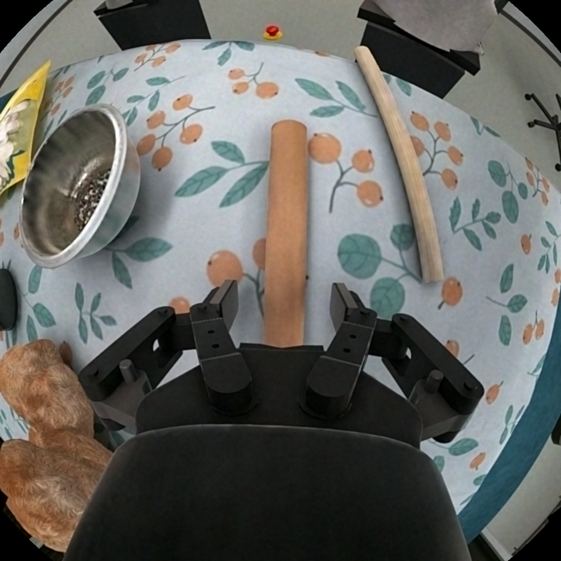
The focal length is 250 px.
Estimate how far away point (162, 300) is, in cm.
18.2
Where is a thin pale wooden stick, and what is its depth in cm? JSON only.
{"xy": [414, 179], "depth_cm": 16.0}
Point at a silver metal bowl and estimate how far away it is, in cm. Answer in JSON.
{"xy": [46, 228], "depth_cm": 14.9}
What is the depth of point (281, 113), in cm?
17.8
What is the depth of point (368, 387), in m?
0.067
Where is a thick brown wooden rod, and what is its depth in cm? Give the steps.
Position in the image: (284, 322)
Opposite edges: (266, 233), (306, 234)
Apparent span = √((306 − 266)² + (234 − 233)²) = 40 px
True span ≈ 2.6 cm
Depth = focal length × true span / apparent span = 250 × 2.6 / 40 = 16.2 cm
